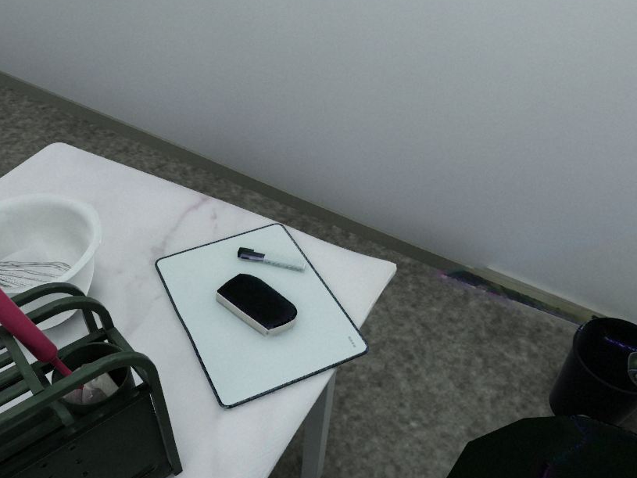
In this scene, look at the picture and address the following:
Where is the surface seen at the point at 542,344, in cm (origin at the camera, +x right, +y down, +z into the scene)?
(65.2, 30.9, 174.7)

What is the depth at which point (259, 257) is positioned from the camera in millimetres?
933

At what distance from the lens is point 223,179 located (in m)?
2.222

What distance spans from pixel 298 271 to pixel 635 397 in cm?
92.1

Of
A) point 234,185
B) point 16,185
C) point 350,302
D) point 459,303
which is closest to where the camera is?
point 350,302

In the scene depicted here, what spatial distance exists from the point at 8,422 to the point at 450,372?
137.3 cm

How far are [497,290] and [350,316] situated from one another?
1123 mm

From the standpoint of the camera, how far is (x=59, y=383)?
47.4 cm

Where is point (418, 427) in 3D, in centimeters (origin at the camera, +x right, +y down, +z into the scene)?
(25.8, 48.7, 152.9)

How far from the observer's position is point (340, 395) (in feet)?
5.186

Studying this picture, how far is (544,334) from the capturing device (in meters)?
1.775

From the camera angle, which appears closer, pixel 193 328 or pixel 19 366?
pixel 19 366

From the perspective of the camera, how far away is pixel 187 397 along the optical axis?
764 millimetres

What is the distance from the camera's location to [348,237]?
6.656 ft

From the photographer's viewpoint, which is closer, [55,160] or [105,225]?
[105,225]

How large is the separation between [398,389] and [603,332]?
0.542 m

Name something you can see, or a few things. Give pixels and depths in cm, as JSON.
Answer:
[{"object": "whiteboard", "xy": [237, 382], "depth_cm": 77.8}]

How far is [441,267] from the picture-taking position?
193.2 cm
